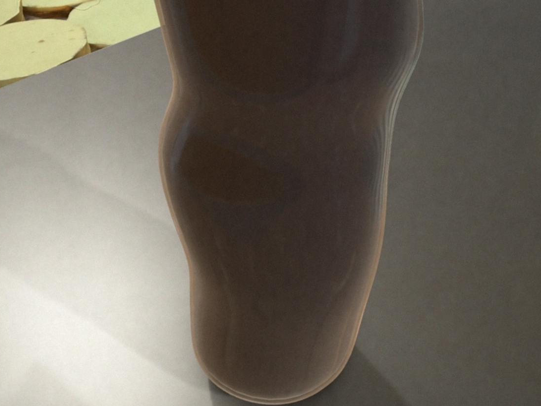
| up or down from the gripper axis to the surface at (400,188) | down |
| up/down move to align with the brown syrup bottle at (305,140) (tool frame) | 0.03 meters up |
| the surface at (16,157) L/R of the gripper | left |
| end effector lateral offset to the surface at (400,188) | 0.07 meters right |
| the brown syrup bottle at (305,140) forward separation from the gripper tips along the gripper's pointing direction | 0.06 meters |
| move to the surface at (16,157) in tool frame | 0.18 meters left / 0.07 meters down / 0.30 meters forward |
